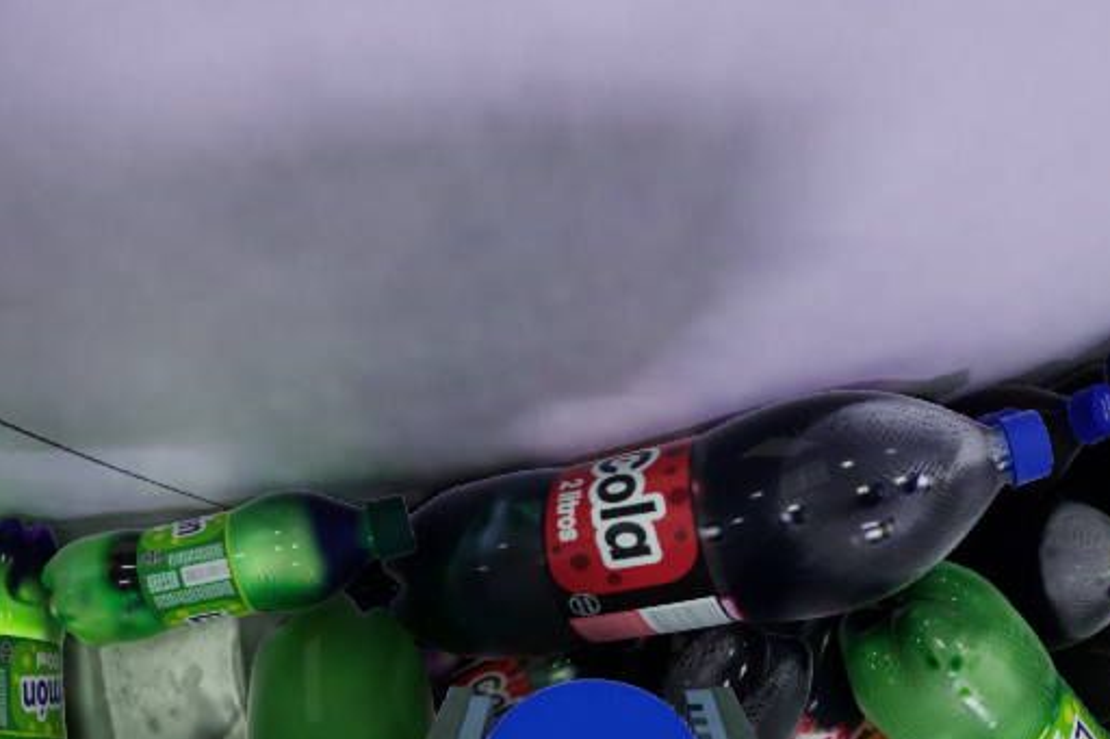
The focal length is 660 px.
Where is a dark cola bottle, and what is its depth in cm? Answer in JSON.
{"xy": [666, 532], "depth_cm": 25.9}
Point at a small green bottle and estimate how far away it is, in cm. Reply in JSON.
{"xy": [16, 555], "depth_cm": 23.2}
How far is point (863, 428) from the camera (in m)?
0.237
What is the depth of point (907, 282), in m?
0.158
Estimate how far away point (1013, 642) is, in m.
0.256
